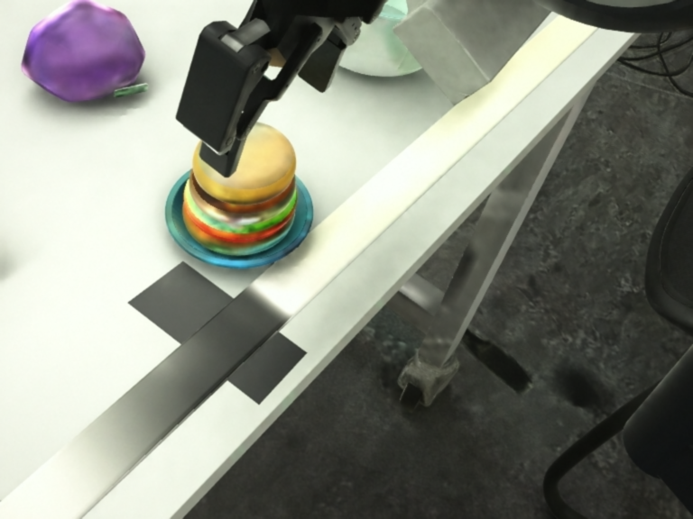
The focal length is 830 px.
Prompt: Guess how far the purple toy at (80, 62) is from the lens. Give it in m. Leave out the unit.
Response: 0.574

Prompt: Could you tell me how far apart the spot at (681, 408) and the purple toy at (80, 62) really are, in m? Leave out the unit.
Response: 0.466

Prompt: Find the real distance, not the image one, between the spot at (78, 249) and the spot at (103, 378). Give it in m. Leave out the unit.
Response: 0.097

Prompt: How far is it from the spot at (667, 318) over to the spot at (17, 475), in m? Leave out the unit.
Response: 0.834

